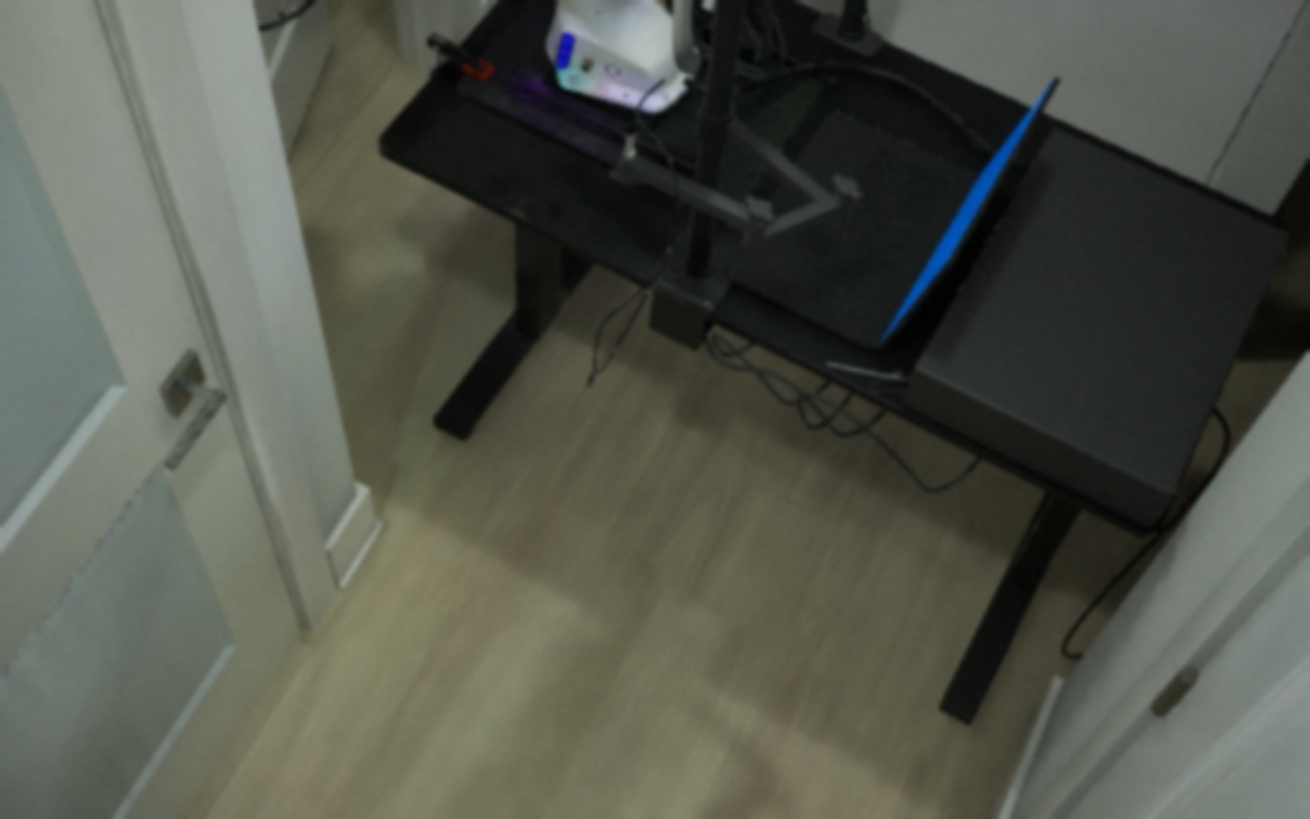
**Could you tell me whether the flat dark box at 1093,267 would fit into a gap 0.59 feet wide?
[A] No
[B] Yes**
A

